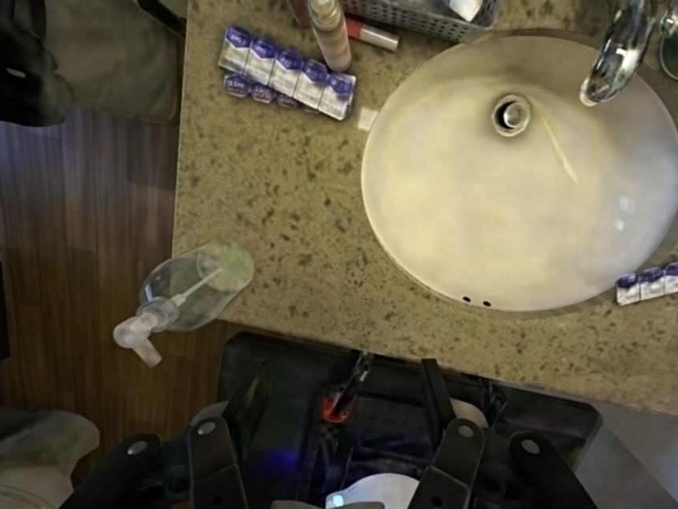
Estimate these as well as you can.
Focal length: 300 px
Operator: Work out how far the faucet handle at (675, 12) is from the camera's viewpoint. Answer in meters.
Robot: about 0.198 meters
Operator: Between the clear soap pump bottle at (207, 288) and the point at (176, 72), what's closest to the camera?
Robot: the clear soap pump bottle at (207, 288)
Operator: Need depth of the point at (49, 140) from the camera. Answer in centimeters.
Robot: about 128.3 centimeters
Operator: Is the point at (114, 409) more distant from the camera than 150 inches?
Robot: nope
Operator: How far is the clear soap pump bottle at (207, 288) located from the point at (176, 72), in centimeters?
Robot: about 118.6 centimeters
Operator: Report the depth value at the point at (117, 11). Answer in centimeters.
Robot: about 85.2 centimeters
